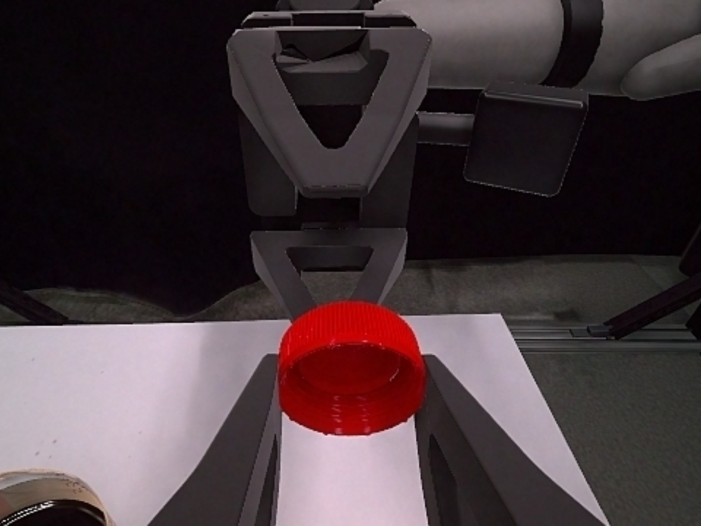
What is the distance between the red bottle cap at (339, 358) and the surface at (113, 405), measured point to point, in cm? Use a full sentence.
The real-world distance between the red bottle cap at (339, 358) and the surface at (113, 405) is approximately 24.8 centimetres.

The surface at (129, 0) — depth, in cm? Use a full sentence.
The distance from the camera to the surface at (129, 0) comes out to 76.0 centimetres.

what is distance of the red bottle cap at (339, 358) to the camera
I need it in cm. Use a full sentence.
Along the camera's viewing axis, the red bottle cap at (339, 358) is 9.5 centimetres out.

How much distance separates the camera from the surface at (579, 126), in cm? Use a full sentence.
Relative to the camera, the surface at (579, 126) sits at a depth of 18.1 centimetres.

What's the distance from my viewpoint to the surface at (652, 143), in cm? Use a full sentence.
The estimated depth of the surface at (652, 143) from the camera is 129.4 centimetres.

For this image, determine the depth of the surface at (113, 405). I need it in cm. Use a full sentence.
The surface at (113, 405) is at a depth of 27.5 centimetres.

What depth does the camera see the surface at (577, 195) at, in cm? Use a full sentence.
Relative to the camera, the surface at (577, 195) sits at a depth of 138.3 centimetres.

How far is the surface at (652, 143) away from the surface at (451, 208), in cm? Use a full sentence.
The surface at (652, 143) and the surface at (451, 208) sit about 56.6 centimetres from each other.

